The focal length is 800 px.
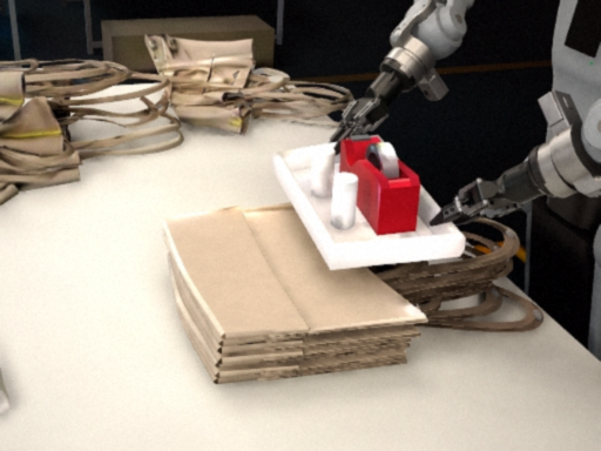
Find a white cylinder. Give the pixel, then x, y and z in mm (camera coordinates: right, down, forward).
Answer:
(343,192), at (61, -48, 1138)

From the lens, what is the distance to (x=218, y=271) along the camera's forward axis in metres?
1.130

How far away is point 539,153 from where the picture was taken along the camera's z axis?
3.309 ft

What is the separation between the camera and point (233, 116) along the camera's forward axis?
1.863m

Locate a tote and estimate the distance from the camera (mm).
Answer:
(142,133), 1780 mm

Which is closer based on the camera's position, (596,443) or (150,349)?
(596,443)

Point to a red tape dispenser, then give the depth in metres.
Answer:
(390, 192), 1.128 metres

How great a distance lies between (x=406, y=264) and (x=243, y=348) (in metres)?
0.287

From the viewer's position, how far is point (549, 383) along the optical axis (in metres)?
1.123

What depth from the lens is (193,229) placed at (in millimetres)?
1237

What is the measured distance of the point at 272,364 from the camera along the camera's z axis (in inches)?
42.45

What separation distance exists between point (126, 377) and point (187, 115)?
912mm

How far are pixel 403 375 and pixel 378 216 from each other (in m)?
0.227

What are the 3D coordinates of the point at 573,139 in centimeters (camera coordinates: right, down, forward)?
(33.3, -10.5, 97.1)

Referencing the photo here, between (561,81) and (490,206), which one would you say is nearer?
(490,206)

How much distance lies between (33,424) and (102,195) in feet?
2.150

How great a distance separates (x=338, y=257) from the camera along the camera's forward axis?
106.7 cm

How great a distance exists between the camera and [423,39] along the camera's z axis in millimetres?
1386

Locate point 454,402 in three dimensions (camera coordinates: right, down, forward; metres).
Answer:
(0.208, 0.239, 1.076)

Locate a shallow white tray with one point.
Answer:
(438, 239)
